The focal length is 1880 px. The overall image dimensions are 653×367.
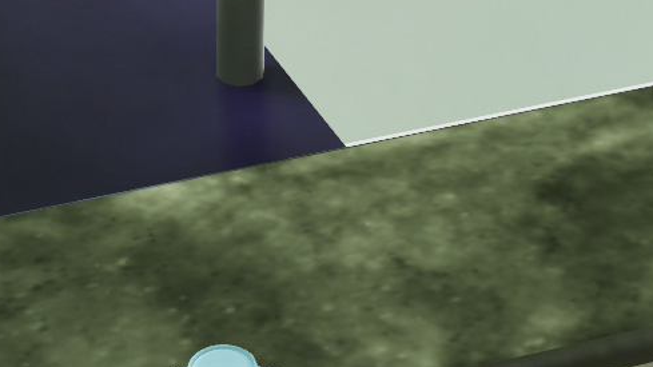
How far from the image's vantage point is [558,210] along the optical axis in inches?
17.27

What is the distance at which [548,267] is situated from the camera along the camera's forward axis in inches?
16.61

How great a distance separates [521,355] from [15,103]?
332mm

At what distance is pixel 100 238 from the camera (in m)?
0.43

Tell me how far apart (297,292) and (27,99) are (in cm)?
29.6

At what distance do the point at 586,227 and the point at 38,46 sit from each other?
336 millimetres

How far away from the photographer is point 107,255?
0.43 metres

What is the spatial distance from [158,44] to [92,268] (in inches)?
11.91

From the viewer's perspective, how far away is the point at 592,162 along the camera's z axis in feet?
1.49

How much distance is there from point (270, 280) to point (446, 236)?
0.04 m

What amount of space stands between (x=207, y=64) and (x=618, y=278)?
0.31m

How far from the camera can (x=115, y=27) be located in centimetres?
72.7

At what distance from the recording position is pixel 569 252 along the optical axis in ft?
1.40

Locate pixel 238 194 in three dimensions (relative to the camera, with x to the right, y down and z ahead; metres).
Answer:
(-0.021, 0.003, 0.445)

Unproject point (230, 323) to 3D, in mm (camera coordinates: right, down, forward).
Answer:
(-21, 30, 407)

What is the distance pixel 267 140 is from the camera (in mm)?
665

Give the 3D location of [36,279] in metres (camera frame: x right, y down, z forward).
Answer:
(-0.065, 0.022, 0.420)

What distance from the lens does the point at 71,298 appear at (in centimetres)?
41.4
